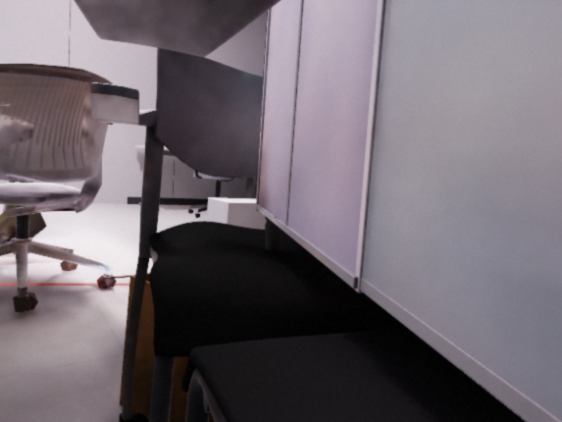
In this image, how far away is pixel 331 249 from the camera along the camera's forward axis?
37.9 cm

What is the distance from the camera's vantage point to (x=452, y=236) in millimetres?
204

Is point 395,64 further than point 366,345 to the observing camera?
No

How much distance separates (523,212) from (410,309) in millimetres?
102

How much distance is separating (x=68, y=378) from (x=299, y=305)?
0.954m

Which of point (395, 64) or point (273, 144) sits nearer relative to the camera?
point (395, 64)

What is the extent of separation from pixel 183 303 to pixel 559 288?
0.352 meters

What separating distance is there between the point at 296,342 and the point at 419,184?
0.164m

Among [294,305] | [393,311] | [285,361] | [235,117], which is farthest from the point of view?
[235,117]

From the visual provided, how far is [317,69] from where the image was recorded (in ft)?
1.475

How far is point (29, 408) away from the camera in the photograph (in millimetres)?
1006

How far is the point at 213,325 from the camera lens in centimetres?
42.0

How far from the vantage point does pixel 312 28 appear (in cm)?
47.7

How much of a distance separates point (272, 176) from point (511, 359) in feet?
1.756

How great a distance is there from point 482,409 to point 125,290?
1.858 metres

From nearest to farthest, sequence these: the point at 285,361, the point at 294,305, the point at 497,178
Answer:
the point at 497,178, the point at 285,361, the point at 294,305

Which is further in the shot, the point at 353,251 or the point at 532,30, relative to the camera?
the point at 353,251

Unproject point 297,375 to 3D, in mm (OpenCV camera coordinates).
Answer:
(11, 106, 272)

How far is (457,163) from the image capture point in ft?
0.664

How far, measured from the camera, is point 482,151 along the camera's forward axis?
185mm

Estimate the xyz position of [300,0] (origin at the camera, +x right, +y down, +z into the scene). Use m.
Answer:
(0.026, -0.270, 0.539)

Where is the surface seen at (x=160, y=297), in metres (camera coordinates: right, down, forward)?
(-0.118, 0.086, 0.427)

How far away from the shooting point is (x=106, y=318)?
157.6cm
